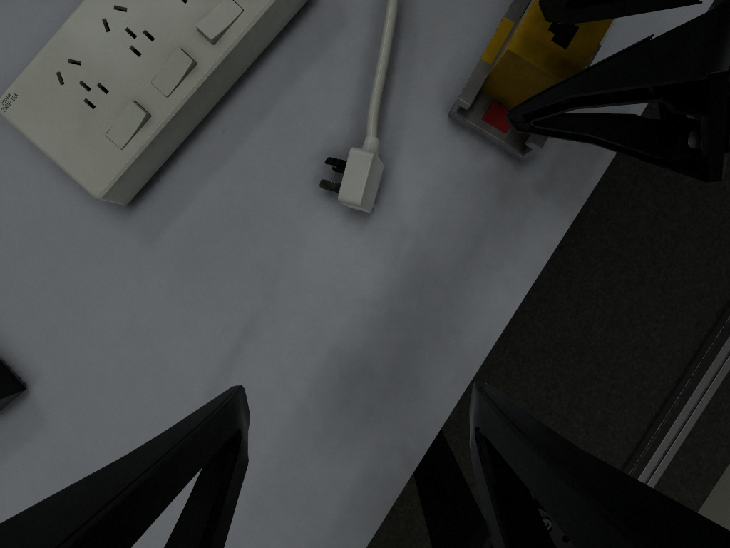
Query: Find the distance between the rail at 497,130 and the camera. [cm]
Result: 22 cm, roughly.
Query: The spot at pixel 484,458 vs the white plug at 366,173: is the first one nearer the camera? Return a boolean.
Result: True
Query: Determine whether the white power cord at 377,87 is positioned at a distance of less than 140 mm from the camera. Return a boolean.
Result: False
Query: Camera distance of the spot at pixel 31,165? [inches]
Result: Depth: 9 in.
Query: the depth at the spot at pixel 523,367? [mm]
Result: Around 857 mm.
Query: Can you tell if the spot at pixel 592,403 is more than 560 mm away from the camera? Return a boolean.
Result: True
